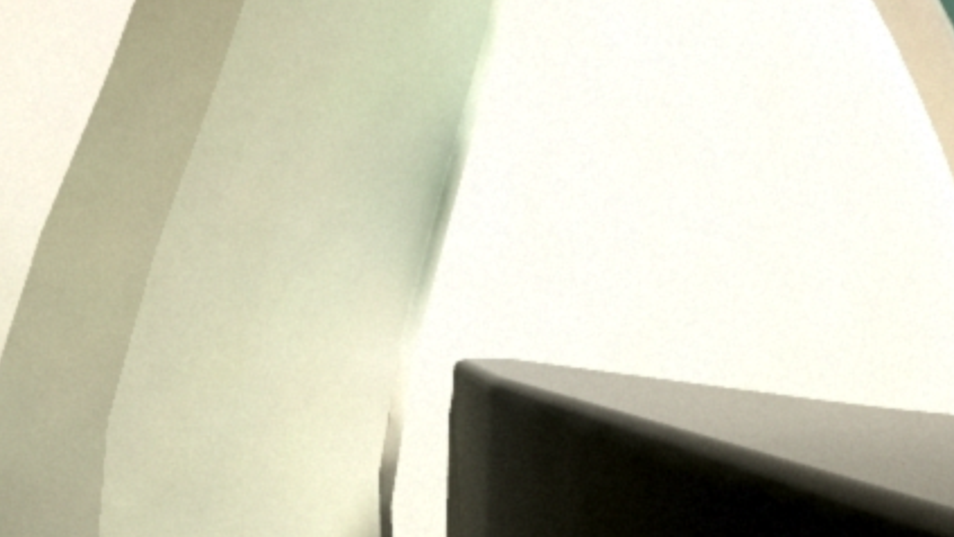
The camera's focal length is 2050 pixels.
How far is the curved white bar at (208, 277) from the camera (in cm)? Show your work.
Actual span ≈ 1.5 cm
Edge pixels: (32, 258), (428, 302)
Span in pixels = sqrt((428 - 32)^2 + (302 - 258)^2) = 398 px
Distance from the camera = focal length * actual span / span in pixels = 2050 * 1.5 / 398 = 7.7 cm
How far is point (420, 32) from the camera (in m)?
0.084
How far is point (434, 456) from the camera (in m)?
0.167
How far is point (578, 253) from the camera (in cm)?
19.4
